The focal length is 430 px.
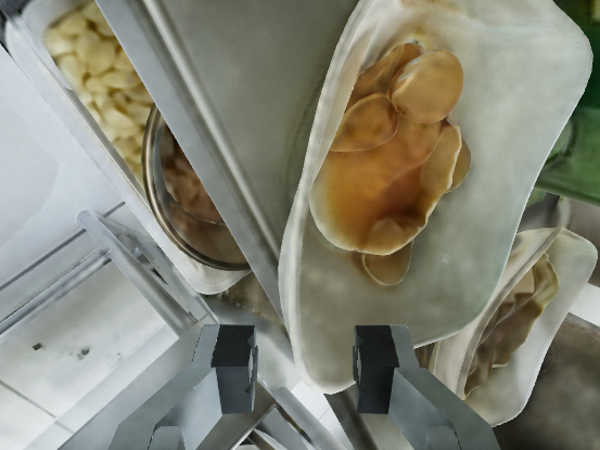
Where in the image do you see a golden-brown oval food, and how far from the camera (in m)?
(365, 119), 0.151 m

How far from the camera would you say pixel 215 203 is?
0.177 meters

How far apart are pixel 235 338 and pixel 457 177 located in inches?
5.43

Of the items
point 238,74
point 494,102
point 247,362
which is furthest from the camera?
point 494,102

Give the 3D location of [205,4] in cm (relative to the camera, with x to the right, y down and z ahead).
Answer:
(-2.6, -6.0, 11.7)

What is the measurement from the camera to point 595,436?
30.8 cm

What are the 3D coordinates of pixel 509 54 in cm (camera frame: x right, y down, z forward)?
(9.0, -7.3, 18.4)

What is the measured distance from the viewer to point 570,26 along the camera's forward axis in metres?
0.166

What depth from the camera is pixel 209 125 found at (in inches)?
5.17

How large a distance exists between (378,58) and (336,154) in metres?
0.039

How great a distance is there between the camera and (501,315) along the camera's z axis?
283 mm

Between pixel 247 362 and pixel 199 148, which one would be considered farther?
pixel 199 148

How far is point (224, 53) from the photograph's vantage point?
0.413 feet

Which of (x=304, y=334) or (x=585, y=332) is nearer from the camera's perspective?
(x=304, y=334)

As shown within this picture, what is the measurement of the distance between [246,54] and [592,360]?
35.5 cm

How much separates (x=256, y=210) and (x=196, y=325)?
27.8 cm

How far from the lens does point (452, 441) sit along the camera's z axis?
3.49 inches

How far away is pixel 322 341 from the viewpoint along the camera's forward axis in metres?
0.160
